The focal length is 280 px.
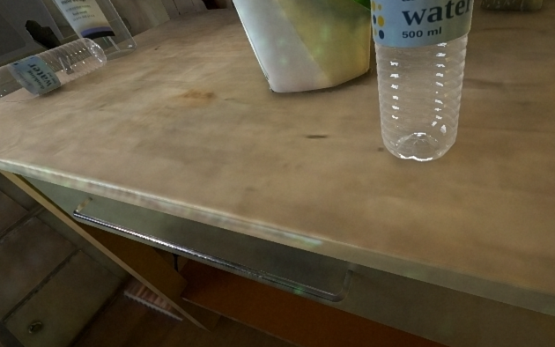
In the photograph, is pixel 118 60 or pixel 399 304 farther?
pixel 118 60

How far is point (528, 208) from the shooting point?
15.9 centimetres

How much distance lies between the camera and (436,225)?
173 millimetres

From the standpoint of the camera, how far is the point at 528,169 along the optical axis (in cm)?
17.6

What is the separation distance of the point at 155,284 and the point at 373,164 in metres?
0.802

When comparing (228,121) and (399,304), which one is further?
(228,121)

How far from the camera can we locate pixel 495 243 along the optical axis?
153 mm

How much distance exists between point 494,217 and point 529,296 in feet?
0.149

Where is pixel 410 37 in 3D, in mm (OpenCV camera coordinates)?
(78, -80, 142)

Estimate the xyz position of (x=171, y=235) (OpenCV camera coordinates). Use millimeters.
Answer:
(-143, 83, 451)

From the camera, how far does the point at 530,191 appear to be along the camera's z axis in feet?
0.542

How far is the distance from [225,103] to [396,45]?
0.262 meters

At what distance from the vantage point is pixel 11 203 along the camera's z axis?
3.234 feet

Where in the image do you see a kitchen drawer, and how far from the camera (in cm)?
(36, 254), 107.0 cm

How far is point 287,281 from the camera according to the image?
289mm

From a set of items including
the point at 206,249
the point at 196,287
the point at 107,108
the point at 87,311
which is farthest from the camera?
the point at 87,311

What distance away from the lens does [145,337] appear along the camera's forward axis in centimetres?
118.2

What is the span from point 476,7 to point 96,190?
0.618 meters
